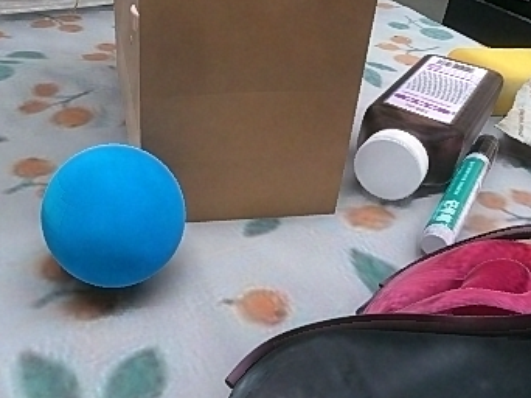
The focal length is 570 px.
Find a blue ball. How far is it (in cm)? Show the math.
Position in the image: (121, 235)
Opposite edges: (40, 216), (184, 216)
Size in pixels = 184 - 40 = 144 px
Actual size ≈ 6.0 cm
Depth = focal length · actual size / size in pixels = 570 · 6.0 / 144 = 23.8 cm
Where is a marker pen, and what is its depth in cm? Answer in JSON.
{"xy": [447, 223], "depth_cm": 29.2}
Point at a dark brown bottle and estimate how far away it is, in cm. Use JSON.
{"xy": [449, 92], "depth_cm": 37.1}
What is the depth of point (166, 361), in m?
0.23
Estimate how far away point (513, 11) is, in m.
0.69
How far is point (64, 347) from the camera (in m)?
0.23
